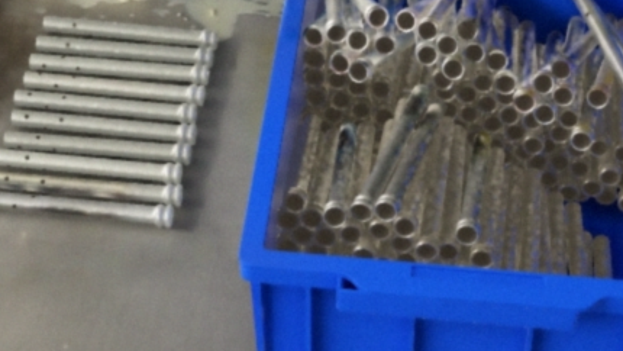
Question: Distance of the spot at pixel (x=99, y=200) from the lens, in m? Tell me briefly.
Answer: Approximately 1.40 m.

Question: What's the spatial distance between the silver rod at pixel (x=55, y=141) and the spot at pixel (x=155, y=70), in m? Tell me briefly.
Answer: 0.10 m or so.

Question: In the actual world, the spot at pixel (x=115, y=128) is how far from the spot at pixel (x=216, y=341), in m? Tell me briefly.
Answer: Close to 0.20 m.

Question: From the spot at pixel (x=312, y=60), how far is the spot at pixel (x=315, y=322), in m? Tell me briefly.
Answer: ~0.22 m

Question: Please tell me the depth of the silver rod at pixel (x=55, y=141) as seen from the camera. (in m) Answer in a sentence.
Answer: The silver rod at pixel (x=55, y=141) sits about 1.43 m away.

Question: Between the spot at pixel (x=99, y=200) and the spot at pixel (x=445, y=300), how far is it, in m? Tell me briefly.
Answer: About 0.33 m apart.

Question: am i right that the spot at pixel (x=445, y=300) is further from camera than the spot at pixel (x=115, y=128)
Answer yes or no.
Answer: No.

Question: Tell me the distance from the camera to the spot at pixel (x=315, y=322). (in m) Answer in a sentence.
Answer: Its depth is about 1.21 m.

